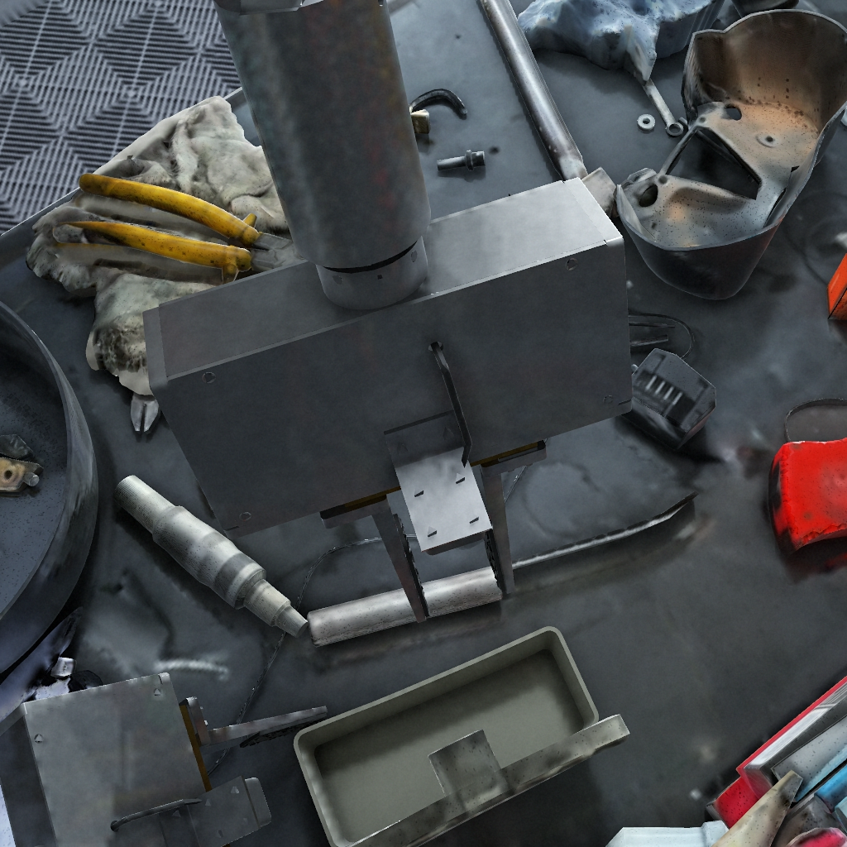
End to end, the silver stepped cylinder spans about 6 inches.
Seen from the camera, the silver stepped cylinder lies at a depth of 26 inches.
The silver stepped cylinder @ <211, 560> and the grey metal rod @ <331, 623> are 3 inches apart.
